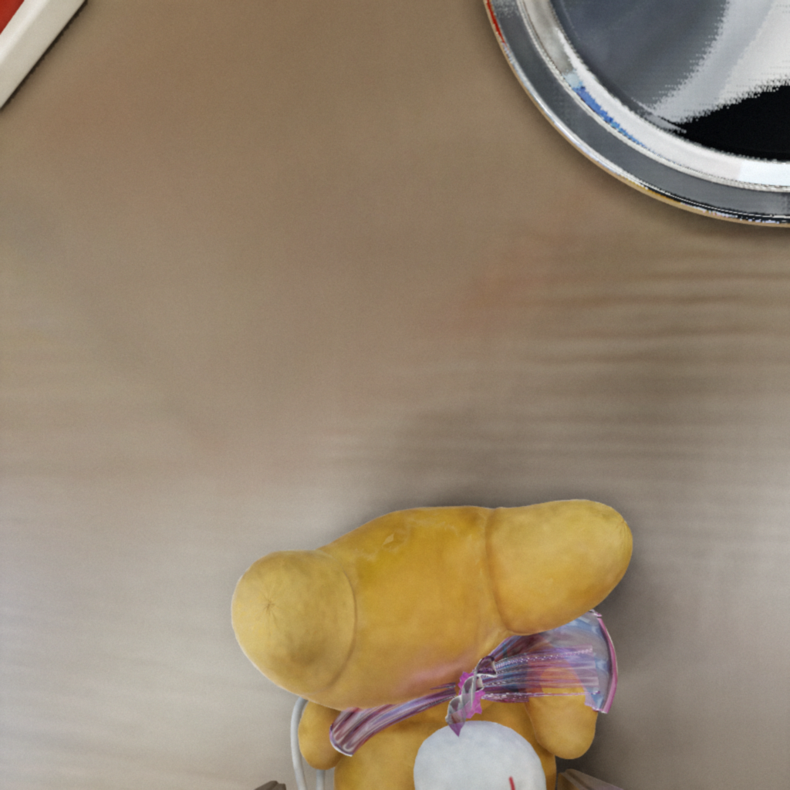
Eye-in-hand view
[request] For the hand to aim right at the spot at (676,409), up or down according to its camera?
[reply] The gripper, to aim squarely at the spot at (676,409), must move in the image up.
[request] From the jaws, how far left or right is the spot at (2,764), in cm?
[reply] The lateral shift required before the jaws line up with the spot at (2,764) is 8.6 centimetres to the left.
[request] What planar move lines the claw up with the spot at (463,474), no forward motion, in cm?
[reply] In the plane perpendicular to the gripper's axis, the tool must move to align with the spot at (463,474) by 0.7 centimetres to the right and 4.5 centimetres up.
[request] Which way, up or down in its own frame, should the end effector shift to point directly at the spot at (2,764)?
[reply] In the gripper's own frame, pointing straight at the spot at (2,764) requires the gripper to move down.
